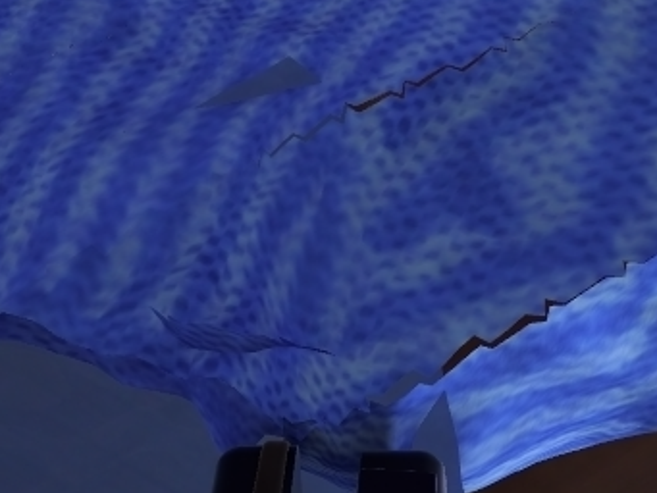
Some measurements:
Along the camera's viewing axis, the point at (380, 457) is 0.127 metres out.
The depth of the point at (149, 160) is 0.149 metres.
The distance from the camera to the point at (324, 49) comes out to 0.145 metres.
